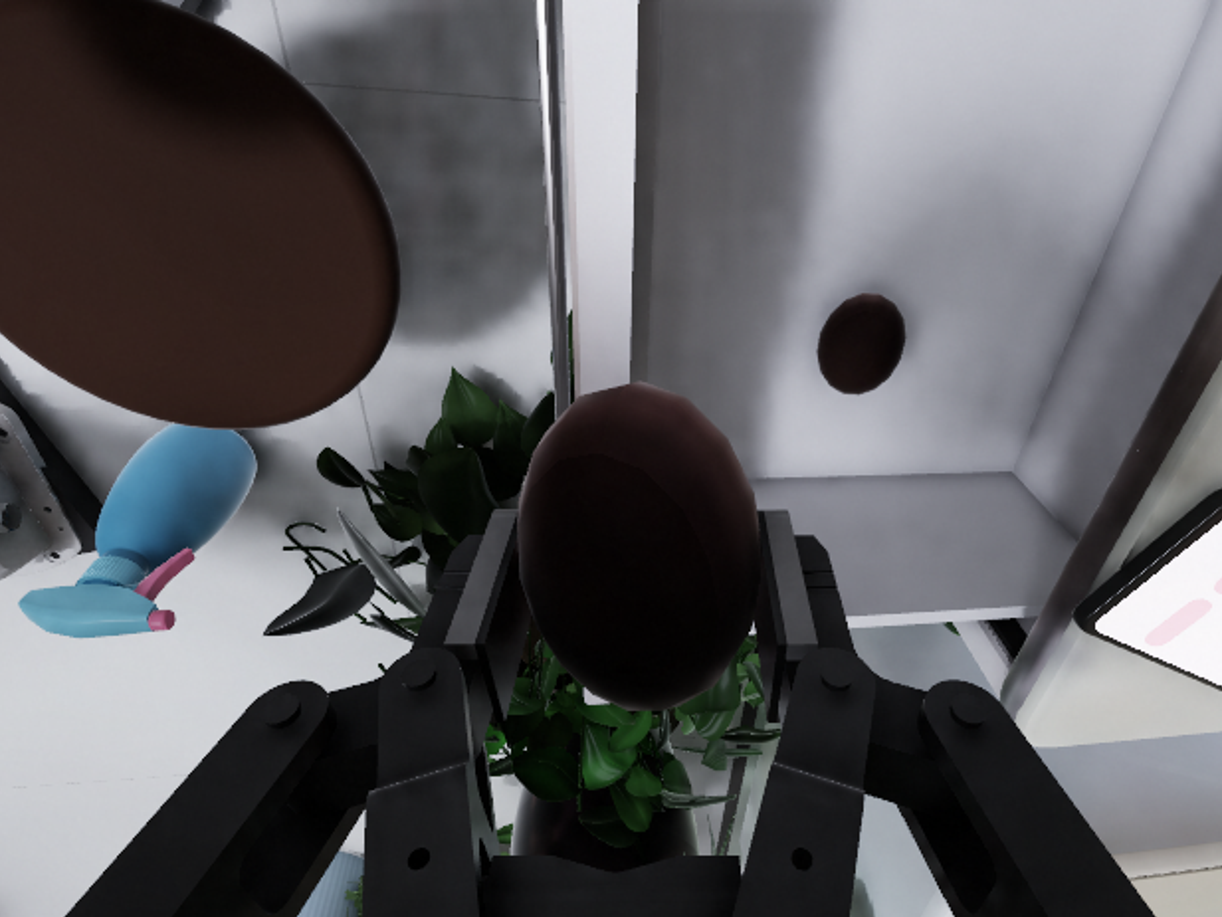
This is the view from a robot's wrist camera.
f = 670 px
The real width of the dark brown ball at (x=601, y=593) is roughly 0.044 m.
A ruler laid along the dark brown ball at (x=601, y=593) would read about 0.063 m.
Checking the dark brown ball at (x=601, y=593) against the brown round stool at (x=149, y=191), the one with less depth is the dark brown ball.
